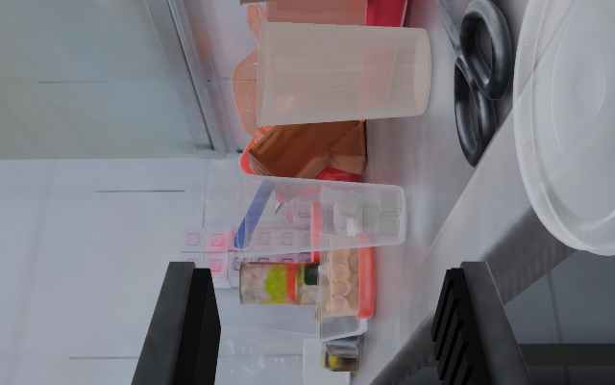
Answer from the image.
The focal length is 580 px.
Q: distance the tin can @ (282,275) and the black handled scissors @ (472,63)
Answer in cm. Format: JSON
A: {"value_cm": 83.9}
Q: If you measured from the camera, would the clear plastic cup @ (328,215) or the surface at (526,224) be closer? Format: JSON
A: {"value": "surface at (526,224)"}
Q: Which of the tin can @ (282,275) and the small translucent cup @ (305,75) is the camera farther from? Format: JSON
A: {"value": "tin can"}
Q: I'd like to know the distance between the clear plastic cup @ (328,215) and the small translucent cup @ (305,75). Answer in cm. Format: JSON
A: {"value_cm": 15.8}
